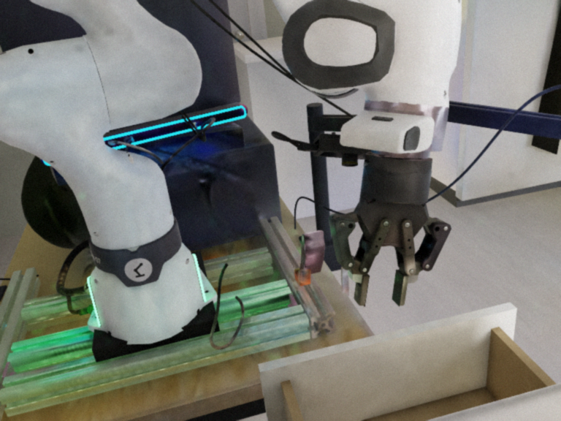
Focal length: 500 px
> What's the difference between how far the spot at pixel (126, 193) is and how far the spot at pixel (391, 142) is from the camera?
139 mm
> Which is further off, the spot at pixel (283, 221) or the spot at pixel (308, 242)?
The spot at pixel (283, 221)
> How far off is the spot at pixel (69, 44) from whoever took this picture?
547 mm
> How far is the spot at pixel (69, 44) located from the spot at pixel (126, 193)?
175 mm
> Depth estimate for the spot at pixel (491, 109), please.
657 mm
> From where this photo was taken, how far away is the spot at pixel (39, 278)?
962 mm
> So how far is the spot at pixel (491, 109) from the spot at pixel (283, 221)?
520 mm
